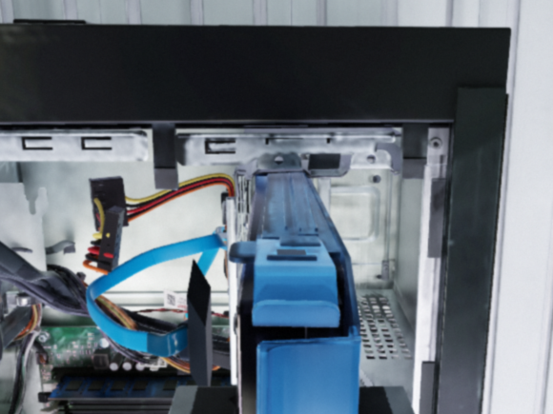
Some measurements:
How far does the camera sit from the memory module near [93, 386]? Write numbers in words.

three hundred eighty-five millimetres

How far does the camera sit from the blue data cable near [198, 307]? Write numbers in words.

one hundred ninety-four millimetres

Which is the closer of the two, the point at [440, 182] or the point at [191, 190]?

the point at [440, 182]

Is the distance from the camera to the point at [107, 388] greater than the distance to the point at [363, 164]?

yep

Which one is deeper in the image, the point at [338, 181] or the point at [320, 297]?

the point at [338, 181]

In this picture, how far from the camera is the point at [109, 404]? Write numbers in words.

four hundred five millimetres

dist the blue data cable near [198, 307] to the point at [363, 164]? Write numbers in words.

eighty-five millimetres

